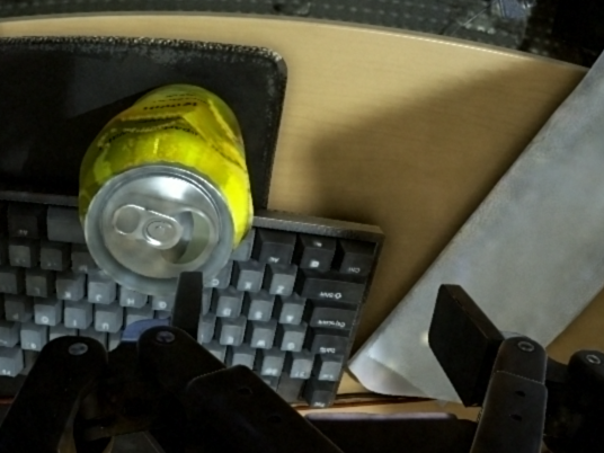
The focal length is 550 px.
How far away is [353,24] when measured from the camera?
0.298 metres

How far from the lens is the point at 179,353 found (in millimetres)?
107

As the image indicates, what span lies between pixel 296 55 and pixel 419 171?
0.101 m

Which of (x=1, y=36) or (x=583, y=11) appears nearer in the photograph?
(x=1, y=36)

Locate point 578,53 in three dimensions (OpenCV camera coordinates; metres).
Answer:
(0.624, -0.397, 1.093)

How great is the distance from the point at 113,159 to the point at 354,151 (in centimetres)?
16.5

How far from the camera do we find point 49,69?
0.265m

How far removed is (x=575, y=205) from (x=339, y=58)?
0.596 ft

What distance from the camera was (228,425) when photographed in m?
0.085

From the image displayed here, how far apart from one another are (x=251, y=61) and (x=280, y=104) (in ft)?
0.093

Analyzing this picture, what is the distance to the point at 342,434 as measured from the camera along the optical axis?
92mm

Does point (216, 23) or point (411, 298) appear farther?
point (411, 298)

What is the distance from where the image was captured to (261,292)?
32.2 centimetres

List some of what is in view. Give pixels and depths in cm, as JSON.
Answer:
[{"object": "white folded sheet", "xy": [603, 134], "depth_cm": 30.3}, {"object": "yellow soda can", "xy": [179, 161], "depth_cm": 18.2}]

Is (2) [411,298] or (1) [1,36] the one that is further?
(2) [411,298]

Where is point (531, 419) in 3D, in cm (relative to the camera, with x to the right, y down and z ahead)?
(4.3, 3.4, 9.1)

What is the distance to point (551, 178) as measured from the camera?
1.047ft

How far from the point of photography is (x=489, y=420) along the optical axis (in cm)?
9.0
